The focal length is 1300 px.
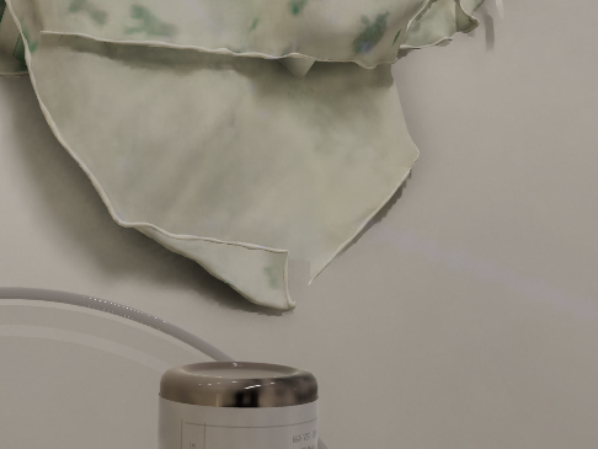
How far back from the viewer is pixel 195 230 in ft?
0.988

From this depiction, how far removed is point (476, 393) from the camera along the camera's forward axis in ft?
1.038

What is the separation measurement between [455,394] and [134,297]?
81 mm

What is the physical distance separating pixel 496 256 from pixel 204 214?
0.083m

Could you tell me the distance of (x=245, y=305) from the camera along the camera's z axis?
0.303 m

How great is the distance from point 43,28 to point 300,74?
6.7 cm

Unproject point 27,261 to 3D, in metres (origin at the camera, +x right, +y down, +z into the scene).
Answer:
(-0.060, 0.008, 0.287)

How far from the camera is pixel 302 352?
303 millimetres

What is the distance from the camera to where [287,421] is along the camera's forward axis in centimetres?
18.6

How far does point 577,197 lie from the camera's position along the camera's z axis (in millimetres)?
362

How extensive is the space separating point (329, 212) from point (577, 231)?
77 mm

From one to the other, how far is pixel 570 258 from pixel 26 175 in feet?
0.481

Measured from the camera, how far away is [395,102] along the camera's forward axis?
1.111ft

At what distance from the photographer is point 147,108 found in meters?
0.295

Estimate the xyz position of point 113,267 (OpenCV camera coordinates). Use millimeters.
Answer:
(-42, 10, 295)

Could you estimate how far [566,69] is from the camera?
0.387 m

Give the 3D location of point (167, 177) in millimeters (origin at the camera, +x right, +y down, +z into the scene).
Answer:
(-30, -11, 296)
